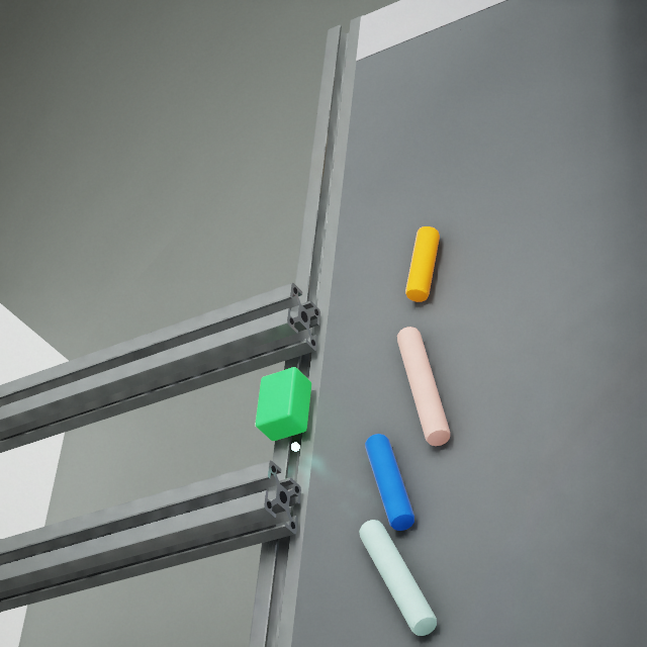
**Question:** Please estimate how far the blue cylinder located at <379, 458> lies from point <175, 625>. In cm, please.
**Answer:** About 119.9cm.

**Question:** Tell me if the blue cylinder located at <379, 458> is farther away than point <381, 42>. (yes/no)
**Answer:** No.

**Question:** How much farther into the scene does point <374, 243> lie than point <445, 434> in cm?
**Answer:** About 12.9cm.

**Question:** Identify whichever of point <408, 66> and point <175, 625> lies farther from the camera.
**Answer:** Point <175, 625>.

